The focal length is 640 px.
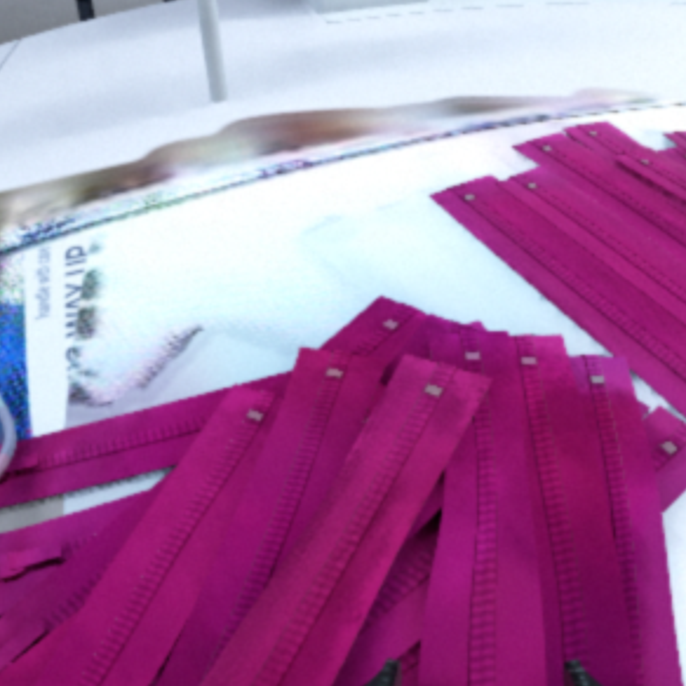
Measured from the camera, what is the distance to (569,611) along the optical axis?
0.510 feet

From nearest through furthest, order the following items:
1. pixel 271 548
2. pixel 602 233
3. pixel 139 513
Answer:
pixel 271 548 < pixel 139 513 < pixel 602 233

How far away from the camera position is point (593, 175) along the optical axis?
1.062ft

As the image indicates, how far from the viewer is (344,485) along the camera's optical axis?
18.7 cm

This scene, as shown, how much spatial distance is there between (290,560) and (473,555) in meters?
0.05

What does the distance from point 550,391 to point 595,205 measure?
5.42 inches

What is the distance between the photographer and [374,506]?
0.18 meters

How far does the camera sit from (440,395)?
8.24 inches

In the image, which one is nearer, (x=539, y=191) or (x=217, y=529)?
(x=217, y=529)

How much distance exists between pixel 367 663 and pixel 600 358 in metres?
0.14

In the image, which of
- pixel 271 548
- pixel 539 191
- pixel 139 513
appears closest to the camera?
pixel 271 548

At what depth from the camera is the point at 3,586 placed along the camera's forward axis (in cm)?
18.3

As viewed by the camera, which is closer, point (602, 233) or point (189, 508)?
point (189, 508)

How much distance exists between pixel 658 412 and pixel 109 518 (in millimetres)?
193

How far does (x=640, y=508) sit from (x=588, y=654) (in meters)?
0.05

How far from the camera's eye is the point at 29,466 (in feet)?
0.70

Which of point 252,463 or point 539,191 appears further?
point 539,191

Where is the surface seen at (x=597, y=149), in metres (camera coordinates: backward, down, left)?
(-0.346, -0.115, -0.149)

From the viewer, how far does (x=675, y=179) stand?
1.016 ft

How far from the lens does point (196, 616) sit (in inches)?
6.39

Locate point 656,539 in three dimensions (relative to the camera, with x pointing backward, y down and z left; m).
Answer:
(-0.169, 0.061, -0.091)

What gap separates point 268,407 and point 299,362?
2.1 centimetres

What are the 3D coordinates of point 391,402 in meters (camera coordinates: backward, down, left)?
(-0.210, 0.020, -0.016)
